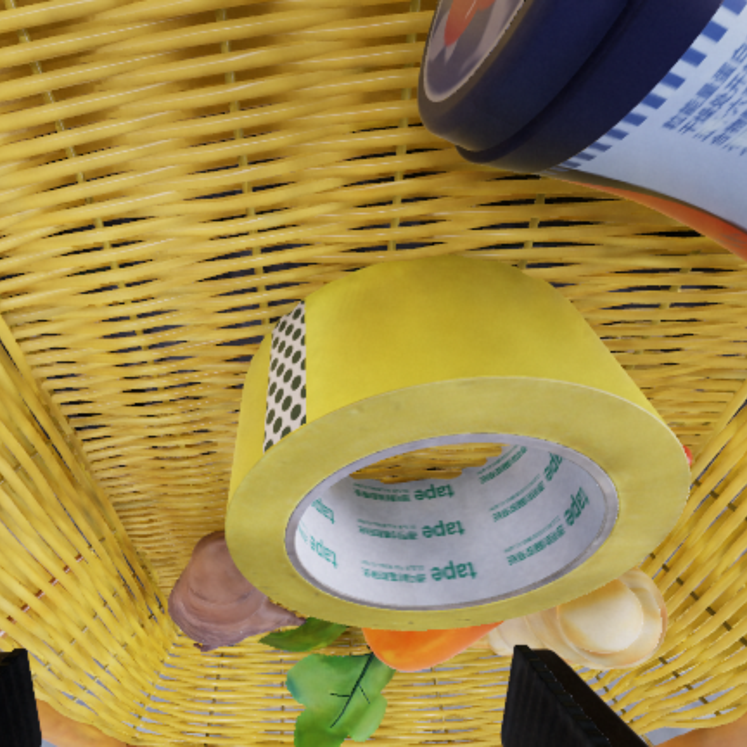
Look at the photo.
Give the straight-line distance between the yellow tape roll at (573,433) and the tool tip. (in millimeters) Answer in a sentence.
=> The Euclidean distance from the gripper fingertips to the yellow tape roll at (573,433) is 72 mm.
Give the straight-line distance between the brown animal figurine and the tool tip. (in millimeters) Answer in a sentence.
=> The Euclidean distance from the gripper fingertips to the brown animal figurine is 116 mm.
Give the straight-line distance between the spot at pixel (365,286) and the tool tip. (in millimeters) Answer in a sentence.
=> The Euclidean distance from the gripper fingertips to the spot at pixel (365,286) is 83 mm.
